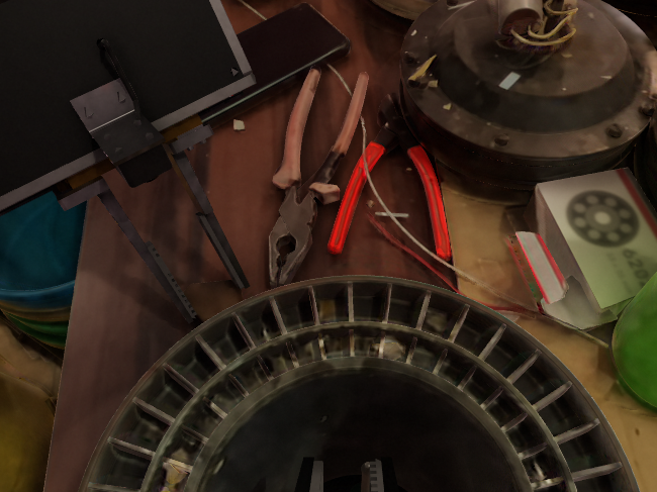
Only counting the approach direction, point <400, 398> is forward of the fingertip plane by 13 millimeters.
The axial distance from the jaws to the red handled pliers located at <388, 135> is 292 millimeters.
Relative to the gripper's fingertips, the pink handled pliers located at <291, 207> are positioned 43 millimeters left, 77 millimeters up and 240 millimeters forward.
The approach depth from the fingertips to the dark brown fan motor located at <555, 89> is about 222 millimeters.
Centering the tool tip on the dark brown fan motor located at <555, 89> calls for a sideways translation of 134 millimeters right.
To reach the red handled pliers located at <388, 135>, the hand has to go right.
The side offset from the fingertips to the white bearing box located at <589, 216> works out to 155 millimeters right.
